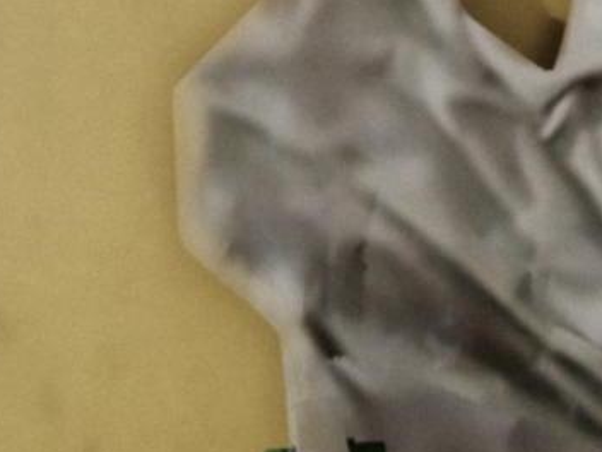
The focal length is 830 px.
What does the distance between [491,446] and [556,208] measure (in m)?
0.048

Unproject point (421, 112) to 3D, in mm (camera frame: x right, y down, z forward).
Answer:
(21, -20, 146)

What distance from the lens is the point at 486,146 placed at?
0.147 meters

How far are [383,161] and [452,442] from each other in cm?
5.9

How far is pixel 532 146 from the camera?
5.79 inches

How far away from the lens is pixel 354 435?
154 millimetres

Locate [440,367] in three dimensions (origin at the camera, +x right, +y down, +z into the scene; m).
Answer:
(0.027, 0.027, 0.159)

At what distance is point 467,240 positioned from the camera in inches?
6.17

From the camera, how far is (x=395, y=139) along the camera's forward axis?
14.7 centimetres

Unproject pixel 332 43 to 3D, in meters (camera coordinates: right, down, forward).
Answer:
(0.006, -0.032, 0.144)

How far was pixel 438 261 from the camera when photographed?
0.508 feet

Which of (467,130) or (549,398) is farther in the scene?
(549,398)

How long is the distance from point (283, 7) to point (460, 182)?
4.4 centimetres

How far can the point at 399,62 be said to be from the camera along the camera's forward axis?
145mm

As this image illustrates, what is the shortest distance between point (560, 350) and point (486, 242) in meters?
0.028

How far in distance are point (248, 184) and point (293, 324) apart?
0.086 feet

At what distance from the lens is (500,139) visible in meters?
0.147

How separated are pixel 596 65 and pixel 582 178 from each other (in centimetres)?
2.0

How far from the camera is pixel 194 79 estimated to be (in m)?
0.144
